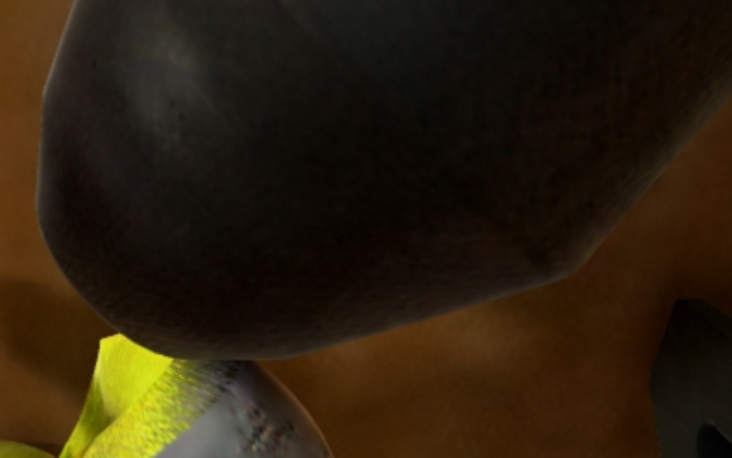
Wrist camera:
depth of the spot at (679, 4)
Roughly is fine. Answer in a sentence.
From the viewpoint of this photo, the spot at (679, 4) is 2 inches away.
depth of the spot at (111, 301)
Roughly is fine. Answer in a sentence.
From the viewpoint of this photo, the spot at (111, 301) is 3 inches away.
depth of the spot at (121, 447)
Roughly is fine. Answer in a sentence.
From the viewpoint of this photo, the spot at (121, 447) is 3 inches away.
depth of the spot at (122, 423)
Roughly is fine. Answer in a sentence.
From the viewpoint of this photo, the spot at (122, 423) is 3 inches away.
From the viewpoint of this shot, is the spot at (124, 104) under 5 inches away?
yes
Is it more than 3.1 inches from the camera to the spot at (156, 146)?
no
